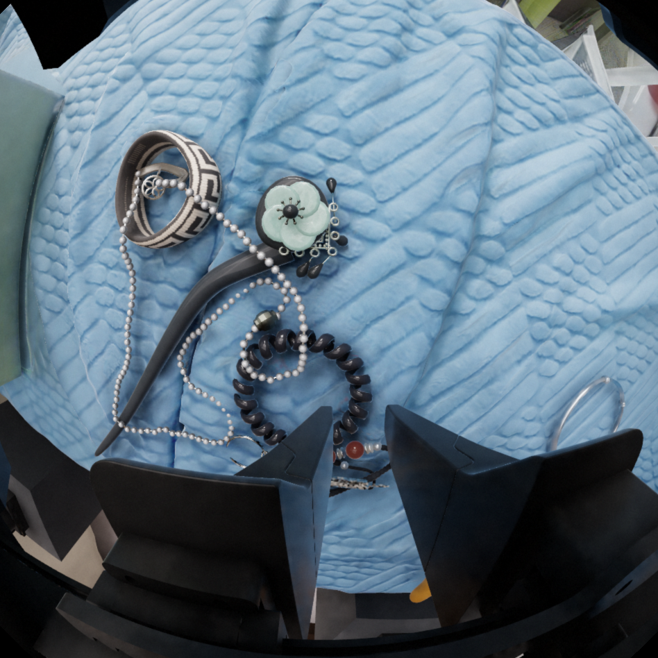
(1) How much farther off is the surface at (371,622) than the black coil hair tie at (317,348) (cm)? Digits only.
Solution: 7.5
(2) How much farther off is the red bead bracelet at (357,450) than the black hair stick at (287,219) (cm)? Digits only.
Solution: 2.5
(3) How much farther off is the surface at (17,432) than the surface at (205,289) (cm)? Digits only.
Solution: 10.5
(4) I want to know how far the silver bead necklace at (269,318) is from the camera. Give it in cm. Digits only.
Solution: 11.3
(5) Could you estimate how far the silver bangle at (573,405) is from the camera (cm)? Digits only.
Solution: 12.6
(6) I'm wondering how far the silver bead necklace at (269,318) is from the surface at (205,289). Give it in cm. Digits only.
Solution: 2.7
